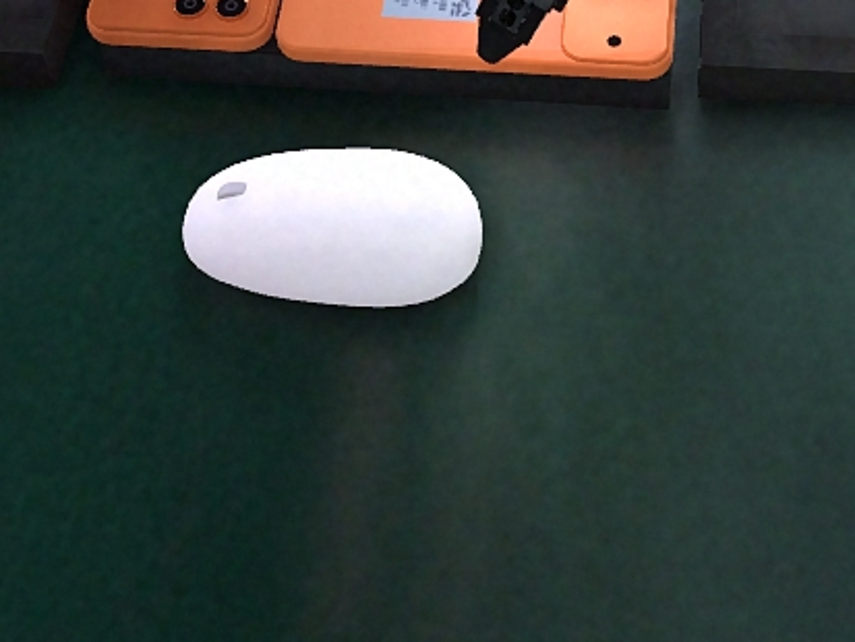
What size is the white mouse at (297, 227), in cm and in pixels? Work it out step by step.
Actual span ≈ 11.4 cm
Edges: (182, 227), (481, 227)
Span in pixels = 481 − 182 = 299 px
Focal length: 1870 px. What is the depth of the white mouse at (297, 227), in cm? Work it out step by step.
Depth = focal length × actual span / span in pixels = 1870 × 11.4 / 299 = 71.3 cm
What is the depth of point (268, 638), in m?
0.64
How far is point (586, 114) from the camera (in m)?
0.78
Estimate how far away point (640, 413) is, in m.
0.69
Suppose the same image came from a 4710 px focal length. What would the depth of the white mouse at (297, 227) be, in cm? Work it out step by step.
Depth = focal length × actual span / span in pixels = 4710 × 11.4 / 299 = 179.6 cm
